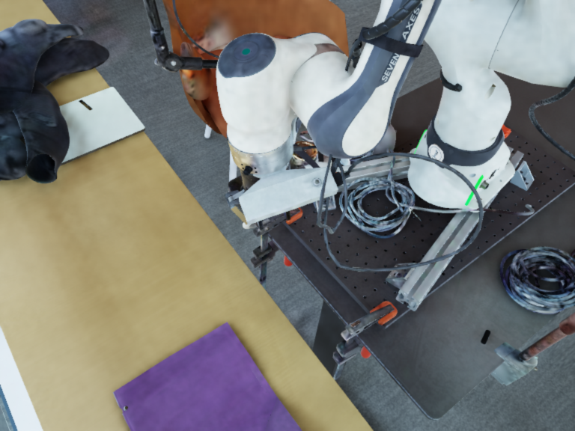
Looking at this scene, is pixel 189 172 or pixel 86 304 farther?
pixel 189 172

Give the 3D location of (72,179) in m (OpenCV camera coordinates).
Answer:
(-0.507, -0.084, 1.185)

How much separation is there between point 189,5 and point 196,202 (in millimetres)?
1038

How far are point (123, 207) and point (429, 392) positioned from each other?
0.75 meters

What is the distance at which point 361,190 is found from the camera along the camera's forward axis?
1.05m

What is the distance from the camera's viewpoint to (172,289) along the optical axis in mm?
1019

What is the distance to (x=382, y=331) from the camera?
0.87 metres

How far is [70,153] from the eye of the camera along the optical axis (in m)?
1.23

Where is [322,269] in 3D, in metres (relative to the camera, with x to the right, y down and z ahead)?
(0.065, 0.101, 0.941)

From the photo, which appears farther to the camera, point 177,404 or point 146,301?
point 146,301

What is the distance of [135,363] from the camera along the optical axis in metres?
0.92

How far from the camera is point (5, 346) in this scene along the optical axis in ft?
5.46

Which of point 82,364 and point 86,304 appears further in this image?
point 86,304

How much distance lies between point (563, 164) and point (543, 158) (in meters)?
0.04

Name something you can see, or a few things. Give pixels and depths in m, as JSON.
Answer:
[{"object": "grey cable coil", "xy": [398, 219], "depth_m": 0.992}, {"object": "dark cable coil", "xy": [525, 297], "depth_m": 0.901}, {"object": "white board", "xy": [98, 123], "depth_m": 1.293}, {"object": "aluminium bar", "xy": [410, 287], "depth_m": 0.863}]

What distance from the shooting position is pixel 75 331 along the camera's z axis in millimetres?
957

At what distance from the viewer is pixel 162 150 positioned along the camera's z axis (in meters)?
2.27

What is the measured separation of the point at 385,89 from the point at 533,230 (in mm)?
631
